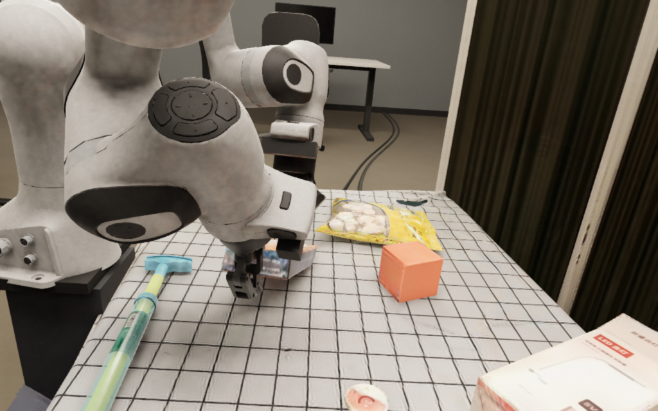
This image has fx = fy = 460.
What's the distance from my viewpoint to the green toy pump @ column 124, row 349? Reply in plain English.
52.8 cm from the camera.

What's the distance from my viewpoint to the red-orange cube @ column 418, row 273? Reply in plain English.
70.5 cm from the camera.

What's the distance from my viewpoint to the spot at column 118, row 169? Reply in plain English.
37.0 cm from the camera.

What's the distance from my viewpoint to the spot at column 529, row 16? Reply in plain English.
125.0 cm from the camera.

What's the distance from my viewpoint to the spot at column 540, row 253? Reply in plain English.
130.0 cm from the camera.

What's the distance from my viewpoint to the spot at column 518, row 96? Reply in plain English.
130.8 cm from the camera.

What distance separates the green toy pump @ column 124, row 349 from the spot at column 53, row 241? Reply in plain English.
Somewhere around 23.5 cm.

